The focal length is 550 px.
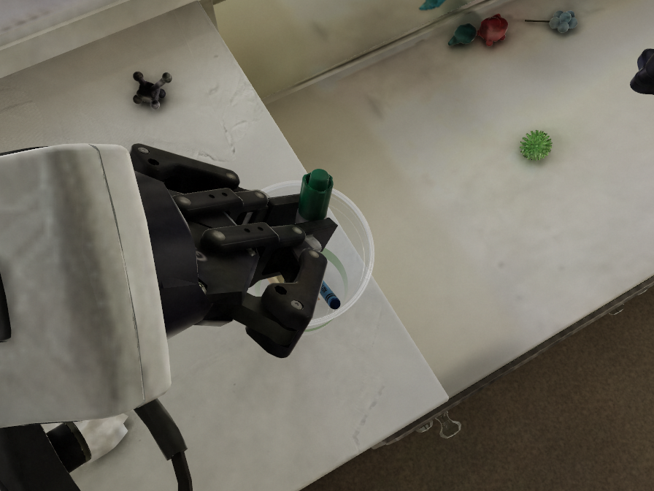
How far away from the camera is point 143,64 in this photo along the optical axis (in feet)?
1.71

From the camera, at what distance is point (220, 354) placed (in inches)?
16.34

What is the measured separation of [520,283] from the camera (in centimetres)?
66.8

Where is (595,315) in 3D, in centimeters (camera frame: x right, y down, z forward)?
(36.7, 9.6, 75.3)

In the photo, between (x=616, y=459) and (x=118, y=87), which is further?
(x=616, y=459)

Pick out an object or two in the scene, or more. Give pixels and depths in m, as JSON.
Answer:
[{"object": "blue-grey flower-shaped ornament", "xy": [563, 19], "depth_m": 0.811}, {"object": "green spiky ball", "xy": [536, 142], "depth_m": 0.704}, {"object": "small dark ornament", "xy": [149, 90], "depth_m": 0.491}, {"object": "red toy", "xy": [491, 32], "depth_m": 0.789}]

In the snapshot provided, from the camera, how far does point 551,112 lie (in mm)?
767

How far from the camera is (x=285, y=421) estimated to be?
0.40 metres

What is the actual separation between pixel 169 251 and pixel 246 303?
1.87 inches

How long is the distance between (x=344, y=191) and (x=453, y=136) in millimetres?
173

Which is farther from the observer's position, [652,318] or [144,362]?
[652,318]

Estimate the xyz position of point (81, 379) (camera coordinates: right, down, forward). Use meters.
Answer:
(-0.055, 0.030, 0.122)

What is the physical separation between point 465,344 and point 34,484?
519 millimetres

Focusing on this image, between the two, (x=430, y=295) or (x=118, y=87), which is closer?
(x=118, y=87)

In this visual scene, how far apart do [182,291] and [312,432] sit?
22.8 cm

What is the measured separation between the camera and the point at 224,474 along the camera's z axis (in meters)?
0.38

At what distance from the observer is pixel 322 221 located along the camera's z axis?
315 mm

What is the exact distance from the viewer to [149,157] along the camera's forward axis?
271 mm
